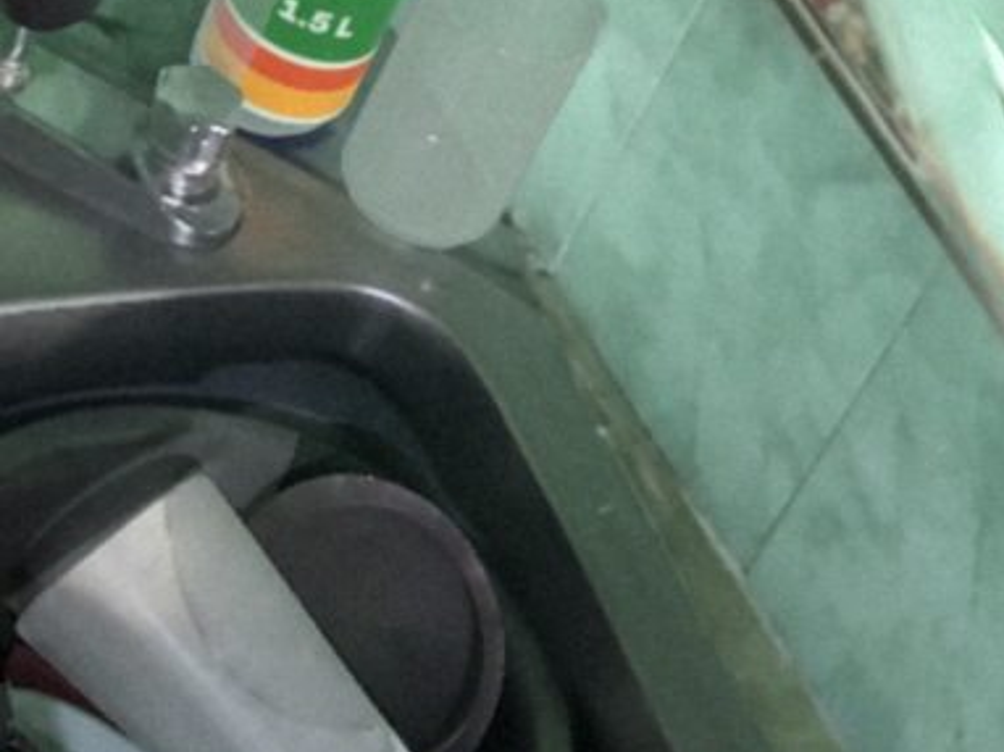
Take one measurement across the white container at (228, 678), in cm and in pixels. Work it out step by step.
Actual size ≈ 10.0 cm
Edges: (139, 744), (311, 618)
Size in pixels = sqrt((311 - 139)^2 + (744 - 618)^2) = 213 px
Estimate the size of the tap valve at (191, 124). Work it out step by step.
Actual size ≈ 6.1 cm
Edges: (176, 189), (206, 65)
Size in pixels = sqrt((206 - 176)^2 + (189 - 65)^2) = 128 px
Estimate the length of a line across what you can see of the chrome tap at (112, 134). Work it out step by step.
Actual size ≈ 5.9 cm
Edges: (73, 196), (135, 99)
Size in pixels = sqrt((135 - 73)^2 + (196 - 99)^2) = 115 px
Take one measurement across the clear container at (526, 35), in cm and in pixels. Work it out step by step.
Actual size ≈ 8.7 cm
Edges: (389, 53), (546, 132)
Size in pixels = sqrt((546 - 389)^2 + (132 - 53)^2) = 176 px
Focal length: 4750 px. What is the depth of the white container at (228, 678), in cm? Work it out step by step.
Depth = focal length * actual size / size in pixels = 4750 * 10.0 / 213 = 223.0 cm
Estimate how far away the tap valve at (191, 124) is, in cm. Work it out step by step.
Depth = focal length * actual size / size in pixels = 4750 * 6.1 / 128 = 226.4 cm
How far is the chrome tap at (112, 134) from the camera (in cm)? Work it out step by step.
Depth = focal length * actual size / size in pixels = 4750 * 5.9 / 115 = 243.7 cm
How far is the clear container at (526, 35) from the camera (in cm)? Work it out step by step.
Depth = focal length * actual size / size in pixels = 4750 * 8.7 / 176 = 234.8 cm
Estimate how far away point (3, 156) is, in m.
2.305
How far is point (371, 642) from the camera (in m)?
2.328
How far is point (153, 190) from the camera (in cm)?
230.3
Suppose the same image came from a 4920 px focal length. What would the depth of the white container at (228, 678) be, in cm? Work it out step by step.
Depth = focal length * actual size / size in pixels = 4920 * 10.0 / 213 = 231.0 cm
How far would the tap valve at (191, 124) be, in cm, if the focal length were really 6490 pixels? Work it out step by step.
Depth = focal length * actual size / size in pixels = 6490 * 6.1 / 128 = 309.3 cm
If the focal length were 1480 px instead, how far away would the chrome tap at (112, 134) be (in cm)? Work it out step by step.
Depth = focal length * actual size / size in pixels = 1480 * 5.9 / 115 = 75.9 cm
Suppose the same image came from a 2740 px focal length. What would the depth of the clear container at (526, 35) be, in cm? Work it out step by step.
Depth = focal length * actual size / size in pixels = 2740 * 8.7 / 176 = 135.4 cm
